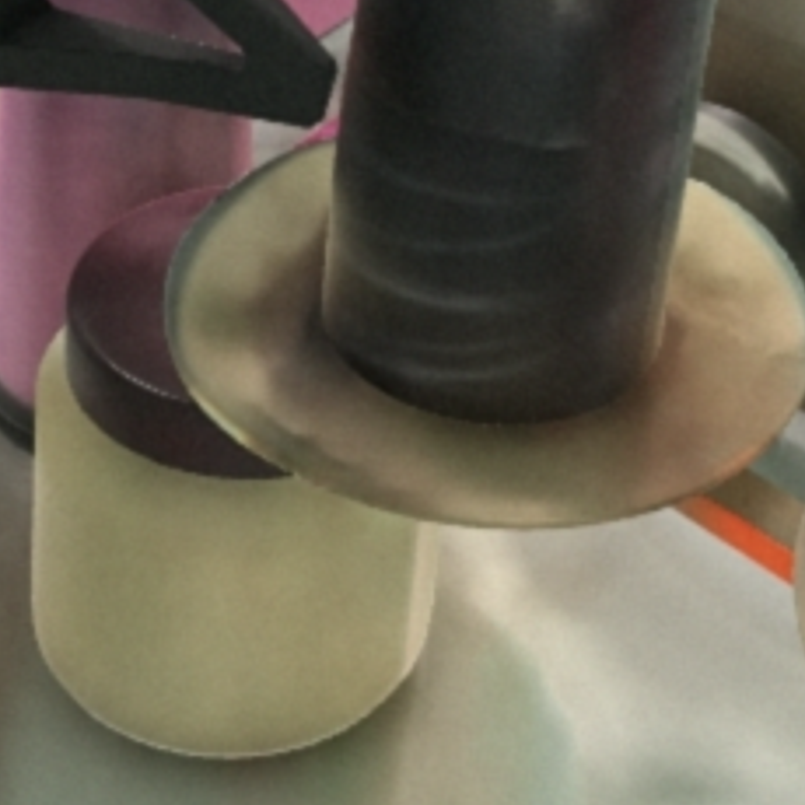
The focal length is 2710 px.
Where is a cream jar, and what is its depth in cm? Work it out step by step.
Position in the image: (229, 652)
Endpoints: (35, 502), (395, 687)
Apparent size = sqrt((395 - 35)^2 + (687 - 502)^2) = 405 px
Physical size: about 9.2 cm
Depth = focal length * physical size / apparent size = 2710 * 9.2 / 405 = 61.6 cm
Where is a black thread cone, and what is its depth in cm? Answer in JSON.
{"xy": [547, 134], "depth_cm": 46.6}
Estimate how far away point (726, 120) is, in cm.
68.0
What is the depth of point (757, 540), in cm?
49.5
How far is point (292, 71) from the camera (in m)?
0.454
